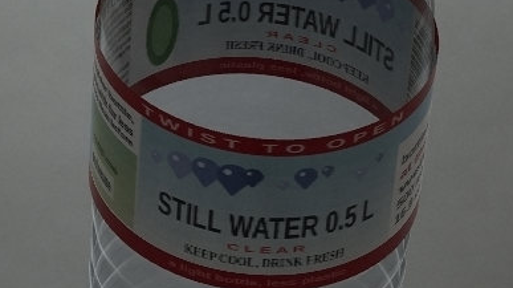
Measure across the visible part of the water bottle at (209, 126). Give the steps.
Real span ≈ 6.3 cm
Opposite edges: (90, 121), (427, 136)
Span in the image = √((427 − 90)² + (136 − 121)²) = 337 px
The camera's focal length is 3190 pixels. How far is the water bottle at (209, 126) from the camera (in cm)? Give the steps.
Distance from the camera = focal length × real span ÷ span in the image = 3190 × 6.3 ÷ 337 = 59.6 cm
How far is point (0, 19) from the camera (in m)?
0.81
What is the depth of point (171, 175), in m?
0.58
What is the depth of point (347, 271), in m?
0.60
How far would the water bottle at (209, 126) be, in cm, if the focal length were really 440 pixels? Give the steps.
Distance from the camera = focal length × real span ÷ span in the image = 440 × 6.3 ÷ 337 = 8.2 cm
